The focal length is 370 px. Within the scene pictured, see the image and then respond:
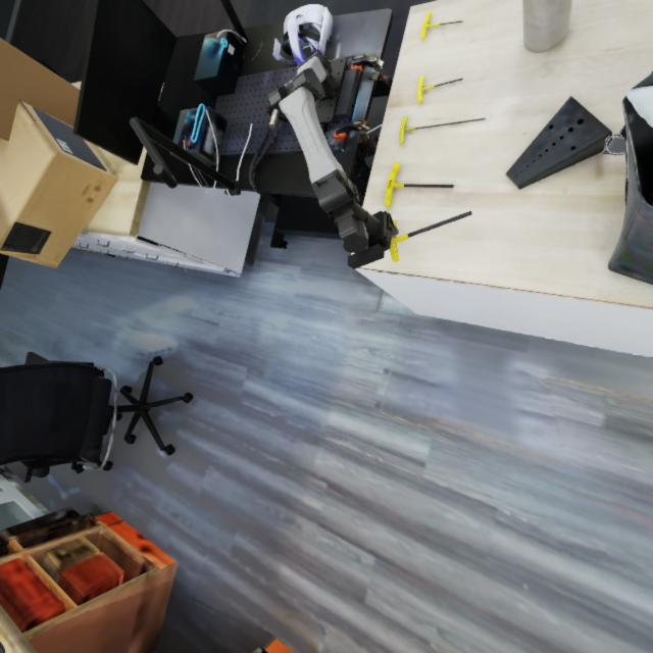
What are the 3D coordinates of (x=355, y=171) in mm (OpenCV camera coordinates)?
(94, -500, 1209)

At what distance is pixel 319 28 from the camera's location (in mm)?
1164

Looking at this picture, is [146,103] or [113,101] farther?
[146,103]

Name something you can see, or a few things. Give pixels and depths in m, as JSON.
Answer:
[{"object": "black stand", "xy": [580, 137], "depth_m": 0.834}, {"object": "yellow handled hex key", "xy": [394, 240], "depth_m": 0.978}, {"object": "headset", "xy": [312, 33], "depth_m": 1.196}]

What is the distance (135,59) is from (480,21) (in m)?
1.196

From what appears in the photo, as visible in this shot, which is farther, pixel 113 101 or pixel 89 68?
pixel 113 101

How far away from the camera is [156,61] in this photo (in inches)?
57.77

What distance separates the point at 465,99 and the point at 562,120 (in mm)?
268

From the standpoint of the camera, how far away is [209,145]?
4.408 ft

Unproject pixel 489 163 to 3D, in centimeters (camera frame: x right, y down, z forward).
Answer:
(41.8, -41.8, 96.0)

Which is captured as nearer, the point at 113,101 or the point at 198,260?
the point at 113,101

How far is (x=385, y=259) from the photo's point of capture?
1.063 meters

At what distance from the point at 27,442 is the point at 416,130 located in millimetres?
2159

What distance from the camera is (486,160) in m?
0.965

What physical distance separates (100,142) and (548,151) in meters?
1.430

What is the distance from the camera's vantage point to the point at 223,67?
1.333 metres

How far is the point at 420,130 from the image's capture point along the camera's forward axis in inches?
41.84

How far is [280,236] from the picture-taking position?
7.351 ft
